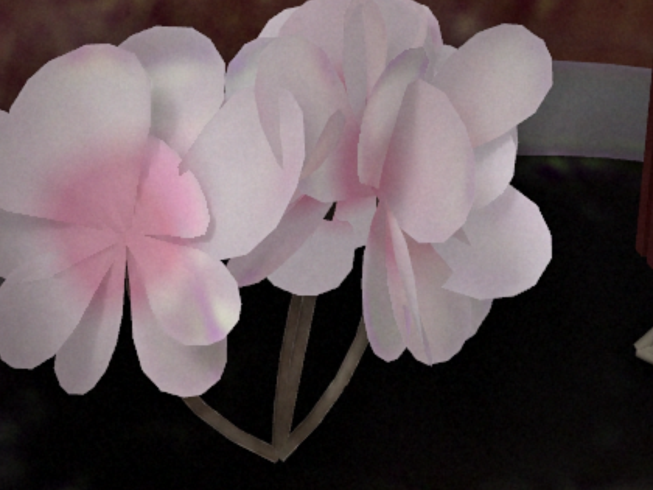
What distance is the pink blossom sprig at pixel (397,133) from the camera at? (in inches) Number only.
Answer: 5.2
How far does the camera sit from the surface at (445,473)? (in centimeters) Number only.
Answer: 15.3
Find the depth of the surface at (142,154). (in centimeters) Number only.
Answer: 12.5
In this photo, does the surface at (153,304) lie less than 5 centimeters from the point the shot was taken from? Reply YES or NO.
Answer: NO.
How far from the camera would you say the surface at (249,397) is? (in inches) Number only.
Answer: 5.9
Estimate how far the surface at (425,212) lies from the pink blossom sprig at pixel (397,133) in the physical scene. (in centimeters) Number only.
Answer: 1.1
